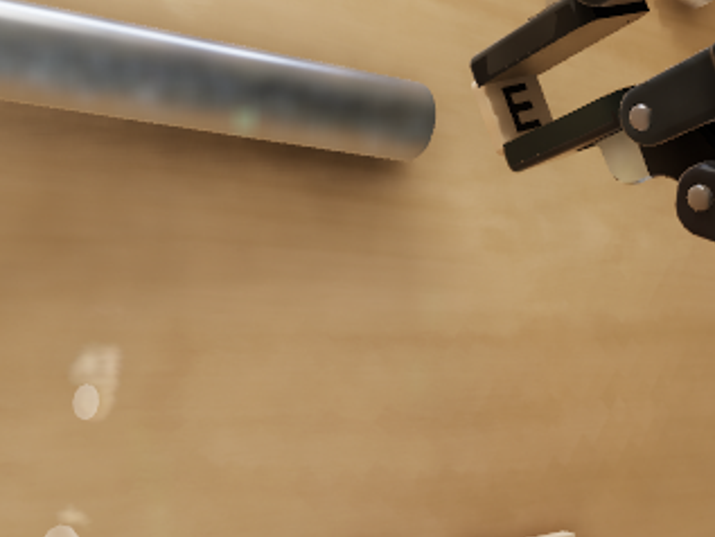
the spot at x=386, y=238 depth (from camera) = 9 inches
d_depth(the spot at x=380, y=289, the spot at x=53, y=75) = 2 inches
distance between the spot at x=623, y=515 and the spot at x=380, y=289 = 4 inches
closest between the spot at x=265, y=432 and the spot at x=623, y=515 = the spot at x=265, y=432
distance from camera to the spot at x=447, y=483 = 9 inches
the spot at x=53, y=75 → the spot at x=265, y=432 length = 4 inches
